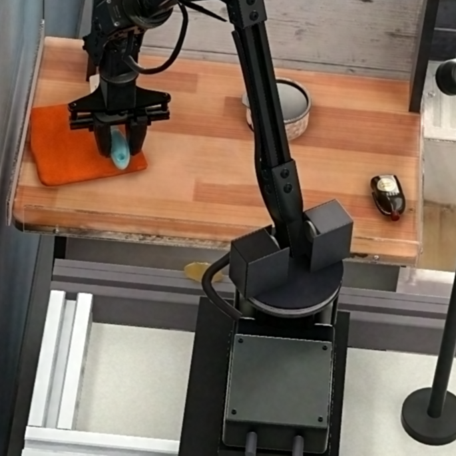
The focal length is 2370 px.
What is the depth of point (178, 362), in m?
2.209
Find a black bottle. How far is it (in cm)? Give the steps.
Pixel: (387, 200)
Edge pixels: (374, 202), (403, 192)
Apparent span = √((403 − 374)² + (202 − 192)²) = 31 px
Real span ≈ 3.0 cm
Depth = focal length × real span / apparent span = 2370 × 3.0 / 31 = 229.4 cm
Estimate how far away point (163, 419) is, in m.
2.162
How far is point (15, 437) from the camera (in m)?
2.802
